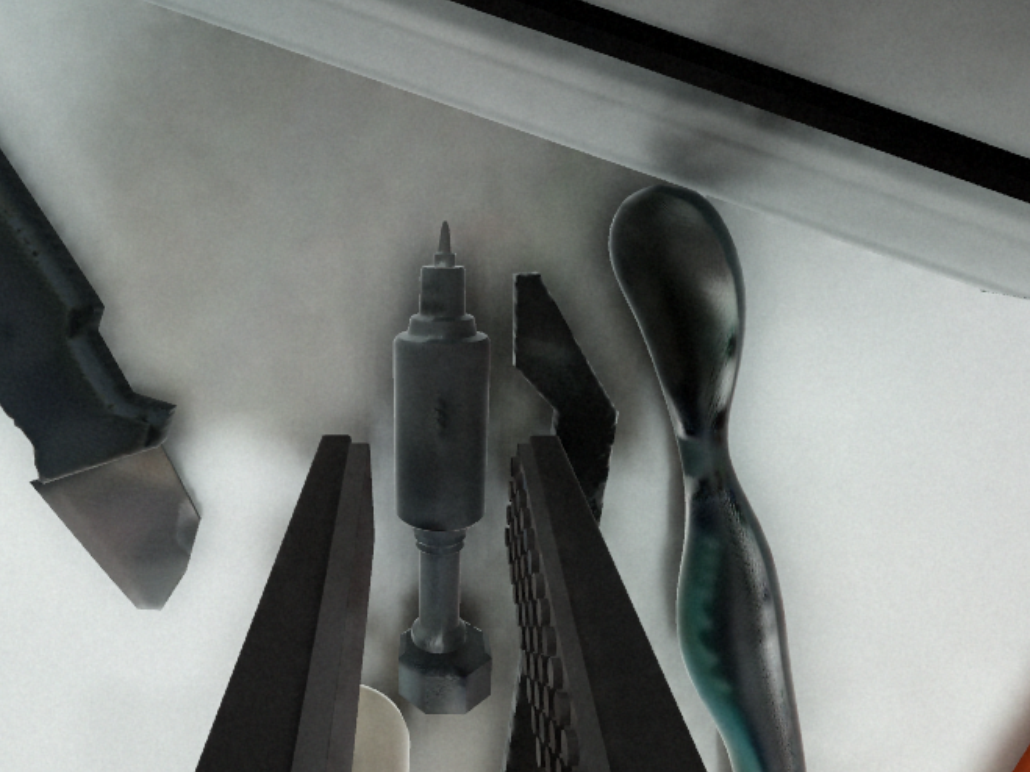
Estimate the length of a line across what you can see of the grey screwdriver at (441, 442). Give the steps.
True size ≈ 8.3 cm
Edge pixels: (441, 225), (443, 713)
Size in pixels = √((443 − 441)² + (713 − 225)²) = 488 px
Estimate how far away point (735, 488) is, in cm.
10.6
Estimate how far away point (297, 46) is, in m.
0.091
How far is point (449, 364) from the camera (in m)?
0.097
